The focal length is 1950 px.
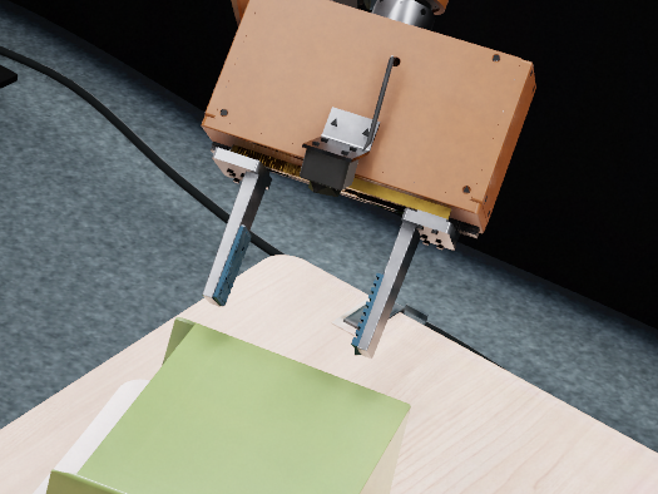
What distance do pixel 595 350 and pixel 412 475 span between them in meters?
1.223

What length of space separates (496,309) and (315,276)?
43.28 inches

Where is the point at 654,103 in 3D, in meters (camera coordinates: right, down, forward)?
(0.386, -0.170, 2.309)

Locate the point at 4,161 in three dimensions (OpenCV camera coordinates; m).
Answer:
(-0.418, -0.111, 2.507)

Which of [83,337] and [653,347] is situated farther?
[653,347]

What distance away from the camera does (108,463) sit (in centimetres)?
94.9

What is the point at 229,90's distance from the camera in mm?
1043

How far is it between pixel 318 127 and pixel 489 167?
93mm

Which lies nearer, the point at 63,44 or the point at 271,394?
the point at 271,394

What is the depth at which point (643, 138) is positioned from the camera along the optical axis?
7.655ft

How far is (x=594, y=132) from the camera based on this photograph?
2.347m

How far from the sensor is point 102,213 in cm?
244.3

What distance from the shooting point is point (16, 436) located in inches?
45.19

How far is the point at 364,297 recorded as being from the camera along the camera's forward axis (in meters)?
1.318

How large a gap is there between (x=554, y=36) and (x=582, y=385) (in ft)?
1.359

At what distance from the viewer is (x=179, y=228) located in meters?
2.442

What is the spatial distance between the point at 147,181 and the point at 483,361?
4.249ft

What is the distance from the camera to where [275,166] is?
1.049 metres

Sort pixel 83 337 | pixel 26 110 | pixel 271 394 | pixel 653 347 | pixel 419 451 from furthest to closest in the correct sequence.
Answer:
pixel 26 110 → pixel 653 347 → pixel 83 337 → pixel 419 451 → pixel 271 394

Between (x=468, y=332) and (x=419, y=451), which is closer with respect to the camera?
(x=419, y=451)

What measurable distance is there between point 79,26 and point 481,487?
1.740 meters

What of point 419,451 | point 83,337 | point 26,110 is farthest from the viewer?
point 26,110

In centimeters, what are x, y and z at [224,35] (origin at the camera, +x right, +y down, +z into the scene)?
(-13.9, -28.3, 260.7)
